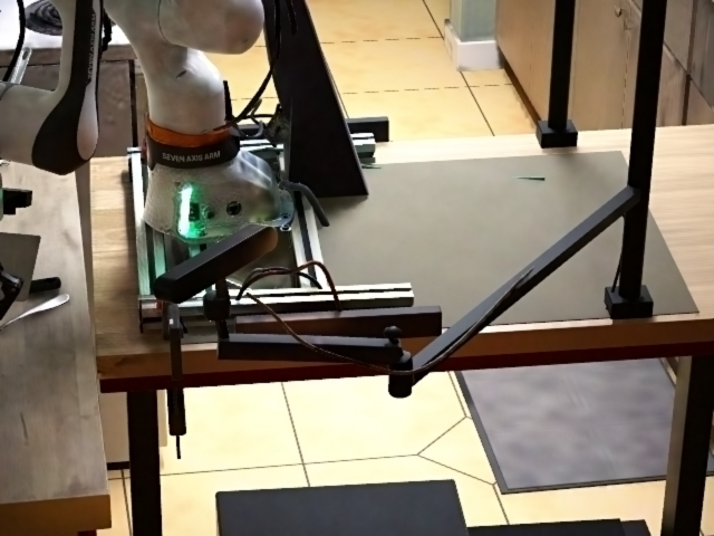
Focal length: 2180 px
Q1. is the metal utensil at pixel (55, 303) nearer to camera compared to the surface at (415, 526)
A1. Yes.

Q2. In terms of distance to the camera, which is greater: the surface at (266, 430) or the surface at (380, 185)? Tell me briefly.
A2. I think the surface at (266, 430).

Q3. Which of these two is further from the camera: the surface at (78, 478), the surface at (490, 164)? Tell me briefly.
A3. The surface at (490, 164).

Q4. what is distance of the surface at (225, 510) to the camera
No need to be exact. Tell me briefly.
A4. 3.9 m from the camera.

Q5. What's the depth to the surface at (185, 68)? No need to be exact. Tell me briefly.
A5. That's 3.1 m.

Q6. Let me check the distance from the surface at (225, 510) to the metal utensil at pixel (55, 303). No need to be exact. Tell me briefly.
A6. Straight line: 0.9 m.

